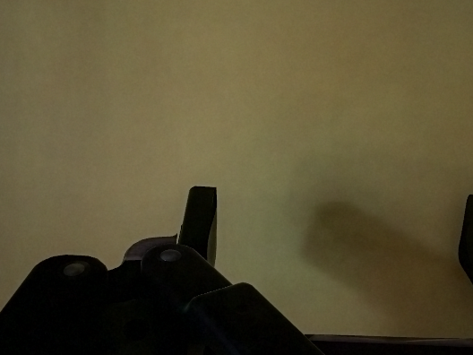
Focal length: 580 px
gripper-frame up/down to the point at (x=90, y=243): 31 millimetres down
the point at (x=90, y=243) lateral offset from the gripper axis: 87 millimetres left
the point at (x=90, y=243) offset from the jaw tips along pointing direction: 35 millimetres
